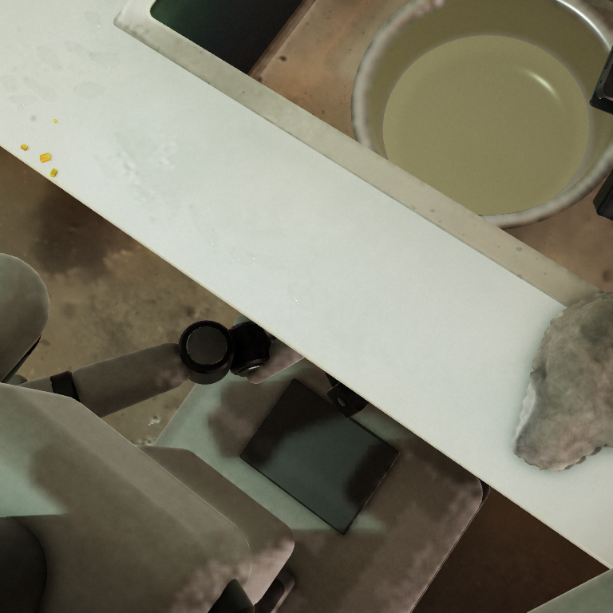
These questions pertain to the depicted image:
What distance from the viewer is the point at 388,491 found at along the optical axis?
1090 millimetres

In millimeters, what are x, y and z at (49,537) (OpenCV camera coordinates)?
(-137, 123, 390)

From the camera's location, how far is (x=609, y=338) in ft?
1.59

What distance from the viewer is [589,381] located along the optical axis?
1.585 feet

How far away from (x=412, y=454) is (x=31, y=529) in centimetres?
77.4

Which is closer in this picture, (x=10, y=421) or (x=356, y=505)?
(x=10, y=421)

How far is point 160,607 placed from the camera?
375 mm

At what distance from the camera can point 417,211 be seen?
56.1cm

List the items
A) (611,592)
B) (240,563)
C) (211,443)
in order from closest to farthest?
1. (611,592)
2. (240,563)
3. (211,443)

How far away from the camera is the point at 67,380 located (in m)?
0.80

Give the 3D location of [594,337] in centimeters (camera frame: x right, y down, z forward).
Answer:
(19.1, 2.0, 48.8)

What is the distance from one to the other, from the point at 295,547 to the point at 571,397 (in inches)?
27.92

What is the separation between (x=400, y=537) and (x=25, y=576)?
786 mm

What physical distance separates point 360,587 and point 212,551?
28.53 inches

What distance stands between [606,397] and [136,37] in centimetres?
47.9

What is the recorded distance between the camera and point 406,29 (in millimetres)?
720

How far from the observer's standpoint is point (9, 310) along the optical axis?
531mm

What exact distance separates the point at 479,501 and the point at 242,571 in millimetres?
712

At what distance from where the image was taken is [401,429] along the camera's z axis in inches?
44.15

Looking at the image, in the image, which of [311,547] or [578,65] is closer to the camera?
[578,65]

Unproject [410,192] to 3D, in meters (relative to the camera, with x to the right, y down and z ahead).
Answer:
(0.080, -0.087, 0.565)

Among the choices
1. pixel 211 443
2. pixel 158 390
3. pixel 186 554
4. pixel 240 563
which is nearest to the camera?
pixel 186 554
